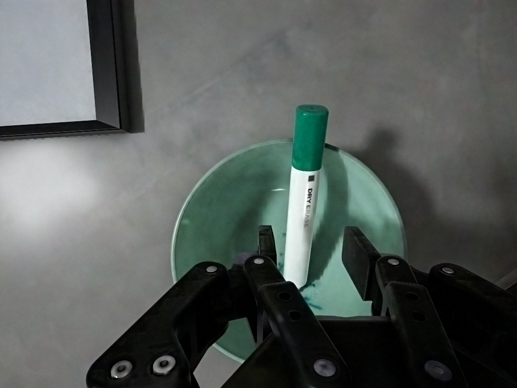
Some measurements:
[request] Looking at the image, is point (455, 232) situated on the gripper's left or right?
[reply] right
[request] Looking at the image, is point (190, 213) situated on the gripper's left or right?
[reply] left
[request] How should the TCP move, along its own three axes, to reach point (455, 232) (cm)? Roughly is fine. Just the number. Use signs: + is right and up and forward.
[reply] [15, -4, 9]
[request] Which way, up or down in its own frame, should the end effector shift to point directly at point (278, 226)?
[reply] down
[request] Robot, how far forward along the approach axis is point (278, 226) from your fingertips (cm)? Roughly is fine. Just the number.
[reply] 9
